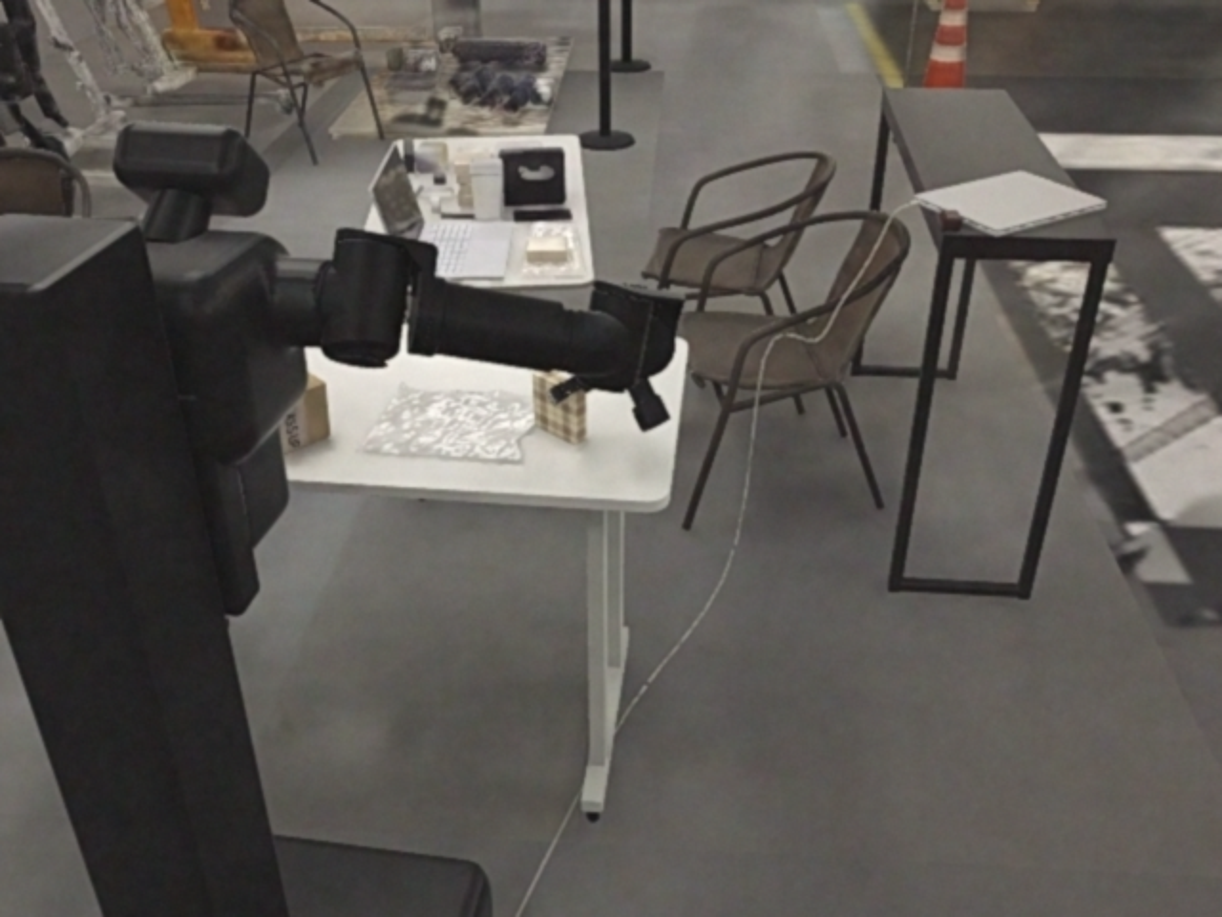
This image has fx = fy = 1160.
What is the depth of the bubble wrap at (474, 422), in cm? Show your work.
Physical size ≈ 26.6 cm
Edges: (380, 417), (530, 426)
Size in the image = sqrt((530 - 380)^2 + (426 - 417)^2) = 150 px
Depth = focal length * physical size / size in the image = 1160 * 26.6 / 150 = 205.7 cm
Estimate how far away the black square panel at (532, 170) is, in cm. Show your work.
Physical size ≈ 15.8 cm
Edges: (532, 147), (532, 205)
Size in the image = 205 - 147 = 58 px
Depth = focal length * physical size / size in the image = 1160 * 15.8 / 58 = 316.0 cm
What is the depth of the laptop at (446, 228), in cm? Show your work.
Physical size ≈ 37.4 cm
Edges: (374, 179), (505, 269)
Size in the image = sqrt((505 - 374)^2 + (269 - 179)^2) = 159 px
Depth = focal length * physical size / size in the image = 1160 * 37.4 / 159 = 272.9 cm
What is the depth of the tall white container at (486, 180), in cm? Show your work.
Physical size ≈ 16.2 cm
Edges: (485, 158), (488, 219)
Size in the image = sqrt((488 - 485)^2 + (219 - 158)^2) = 61 px
Depth = focal length * physical size / size in the image = 1160 * 16.2 / 61 = 308.1 cm
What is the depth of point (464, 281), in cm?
281.1
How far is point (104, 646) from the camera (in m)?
1.16
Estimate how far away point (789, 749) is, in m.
2.44
